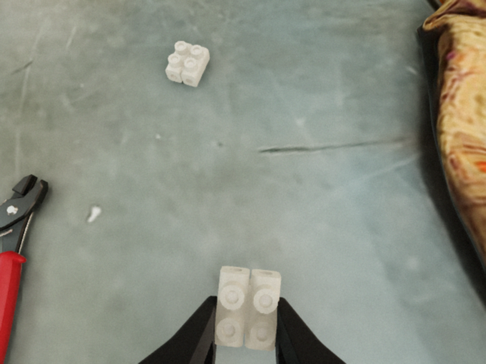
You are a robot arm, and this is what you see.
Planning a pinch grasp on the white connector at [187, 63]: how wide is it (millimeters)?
Roughly 24 millimeters.

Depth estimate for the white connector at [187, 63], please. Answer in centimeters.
I'd estimate 19.0 centimeters.

